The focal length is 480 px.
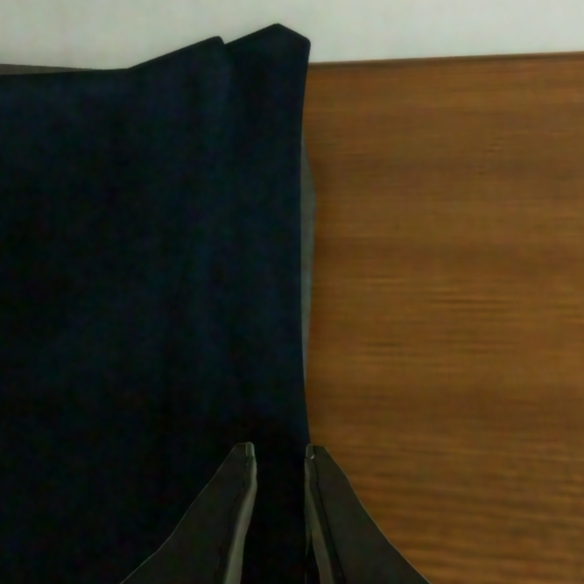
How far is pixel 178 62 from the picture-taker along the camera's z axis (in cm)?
18.0

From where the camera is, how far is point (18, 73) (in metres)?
0.203

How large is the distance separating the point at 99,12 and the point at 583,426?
0.232m

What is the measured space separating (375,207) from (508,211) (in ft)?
0.146

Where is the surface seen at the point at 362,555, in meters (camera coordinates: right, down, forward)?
(0.008, 0.032, 0.060)

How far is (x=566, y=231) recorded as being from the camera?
0.550ft

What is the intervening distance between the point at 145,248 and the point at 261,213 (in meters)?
0.036

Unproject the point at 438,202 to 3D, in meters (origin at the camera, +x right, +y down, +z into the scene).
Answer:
(0.051, -0.032, 0.176)

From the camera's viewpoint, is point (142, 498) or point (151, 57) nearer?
point (142, 498)

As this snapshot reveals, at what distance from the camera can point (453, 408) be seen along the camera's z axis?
13.9 centimetres

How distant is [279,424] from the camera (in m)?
0.109

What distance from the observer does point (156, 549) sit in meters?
0.100

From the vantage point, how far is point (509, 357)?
0.480 feet

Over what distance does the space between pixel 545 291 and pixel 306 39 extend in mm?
115

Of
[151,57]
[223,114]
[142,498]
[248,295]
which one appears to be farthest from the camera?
[151,57]

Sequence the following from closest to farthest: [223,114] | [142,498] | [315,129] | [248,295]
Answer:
[142,498] → [248,295] → [223,114] → [315,129]

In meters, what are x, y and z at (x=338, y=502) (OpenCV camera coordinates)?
(0.007, 0.032, 0.073)

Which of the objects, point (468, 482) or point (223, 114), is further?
point (223, 114)

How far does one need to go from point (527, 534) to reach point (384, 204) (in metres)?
0.109

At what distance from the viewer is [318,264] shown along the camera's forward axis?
0.544ft

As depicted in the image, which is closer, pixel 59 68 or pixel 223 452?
pixel 223 452

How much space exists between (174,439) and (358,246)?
0.091m

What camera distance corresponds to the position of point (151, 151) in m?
0.160
